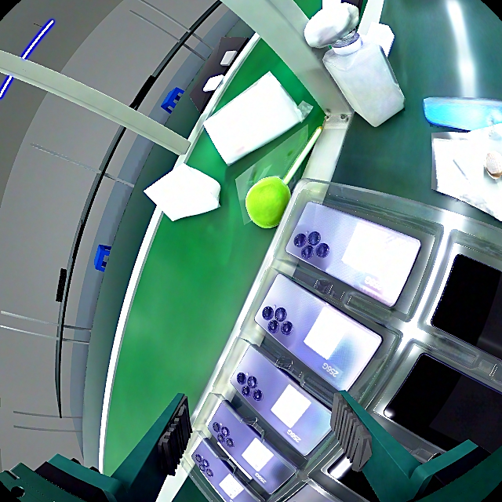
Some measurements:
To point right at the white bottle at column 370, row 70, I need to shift 13.6 centimetres right and 31.3 centimetres up.
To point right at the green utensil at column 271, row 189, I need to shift 2.2 centimetres right and 19.9 centimetres up.
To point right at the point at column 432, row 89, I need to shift 26.5 centimetres right and 34.2 centimetres up.
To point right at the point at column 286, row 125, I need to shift 6.2 centimetres right and 35.7 centimetres up.
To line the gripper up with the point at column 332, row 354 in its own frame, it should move 8.5 centimetres right and 1.3 centimetres down.
